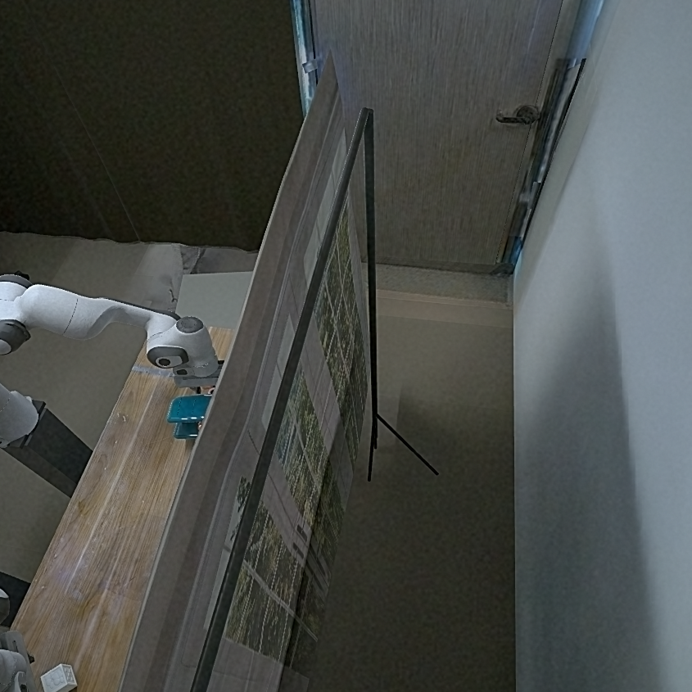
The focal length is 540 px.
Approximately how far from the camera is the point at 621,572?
4.156 feet

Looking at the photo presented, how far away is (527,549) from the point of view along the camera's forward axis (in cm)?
209.0

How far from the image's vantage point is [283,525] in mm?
1226

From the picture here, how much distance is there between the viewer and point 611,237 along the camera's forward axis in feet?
5.41

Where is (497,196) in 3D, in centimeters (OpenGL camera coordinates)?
(77.6, 76.2, -283.6)

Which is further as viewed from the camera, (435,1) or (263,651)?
(435,1)

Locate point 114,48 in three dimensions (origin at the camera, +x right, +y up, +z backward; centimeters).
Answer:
(-102.9, 131.7, -244.0)

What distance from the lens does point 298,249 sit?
3.682ft

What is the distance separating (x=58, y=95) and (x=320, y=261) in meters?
2.46

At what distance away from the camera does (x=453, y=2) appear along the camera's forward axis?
214.8 centimetres

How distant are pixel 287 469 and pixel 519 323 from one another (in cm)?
195.6

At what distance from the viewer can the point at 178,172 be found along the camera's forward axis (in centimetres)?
296.2

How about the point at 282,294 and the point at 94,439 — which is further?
the point at 94,439

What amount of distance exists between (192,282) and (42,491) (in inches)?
49.66

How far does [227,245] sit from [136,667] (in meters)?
3.02

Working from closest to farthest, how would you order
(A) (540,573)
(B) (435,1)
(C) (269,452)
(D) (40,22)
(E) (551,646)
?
(C) (269,452) < (E) (551,646) < (A) (540,573) < (B) (435,1) < (D) (40,22)

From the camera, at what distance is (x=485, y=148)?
8.615ft
